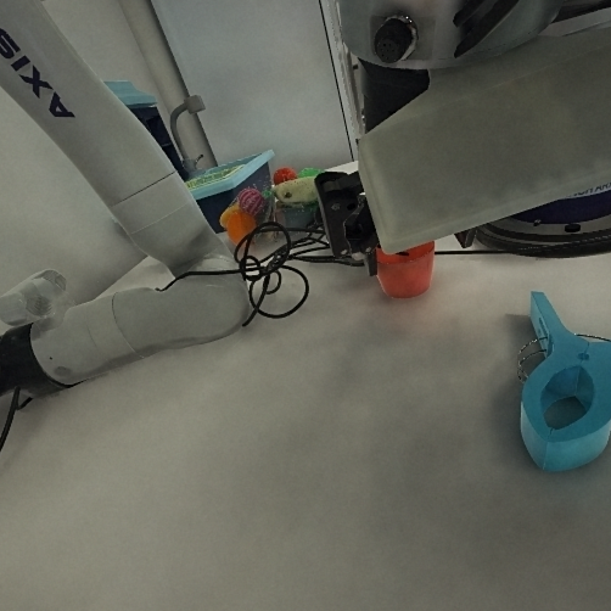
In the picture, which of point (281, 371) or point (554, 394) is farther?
point (281, 371)

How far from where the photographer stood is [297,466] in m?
0.194

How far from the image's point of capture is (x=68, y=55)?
22.6 centimetres

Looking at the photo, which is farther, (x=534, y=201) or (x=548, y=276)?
(x=548, y=276)

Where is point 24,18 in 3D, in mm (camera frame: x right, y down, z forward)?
(-178, -181, 209)

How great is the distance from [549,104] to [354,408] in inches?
7.05

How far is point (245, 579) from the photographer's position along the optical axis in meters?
0.153

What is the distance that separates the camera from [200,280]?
31.3 centimetres

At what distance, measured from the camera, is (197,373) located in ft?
0.994

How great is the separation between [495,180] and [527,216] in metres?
0.278

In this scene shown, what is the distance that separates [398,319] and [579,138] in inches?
7.76

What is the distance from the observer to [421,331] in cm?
26.3

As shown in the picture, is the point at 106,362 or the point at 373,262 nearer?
the point at 373,262

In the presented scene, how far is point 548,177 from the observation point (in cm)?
9.8

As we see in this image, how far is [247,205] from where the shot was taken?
568 mm

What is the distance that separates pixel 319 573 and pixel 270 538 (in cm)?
3.0

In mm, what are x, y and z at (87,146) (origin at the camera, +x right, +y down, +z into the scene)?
(-167, -121, 252)

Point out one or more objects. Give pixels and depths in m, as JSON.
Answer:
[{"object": "blue plastic clamp", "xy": [559, 449], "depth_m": 0.146}]
